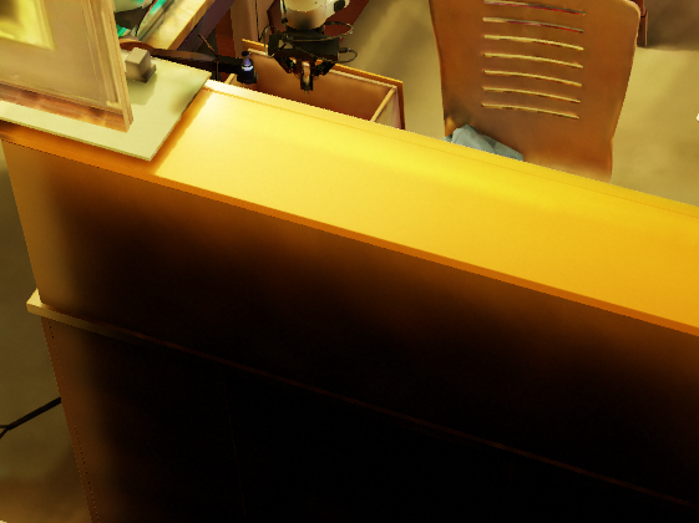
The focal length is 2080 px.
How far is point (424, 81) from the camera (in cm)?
525.6
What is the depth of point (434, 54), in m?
5.327
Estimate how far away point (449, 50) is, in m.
4.336
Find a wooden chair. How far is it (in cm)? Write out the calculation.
Position in the image: (562, 148)
Endpoints: (437, 54), (626, 89)
Size in the image = √((626 − 437)² + (89 − 54)²) = 192 px
Physical size ≈ 40.3 cm
Distance from the camera = focal length × physical size ÷ size in the image = 2080 × 40.3 ÷ 192 = 436.6 cm
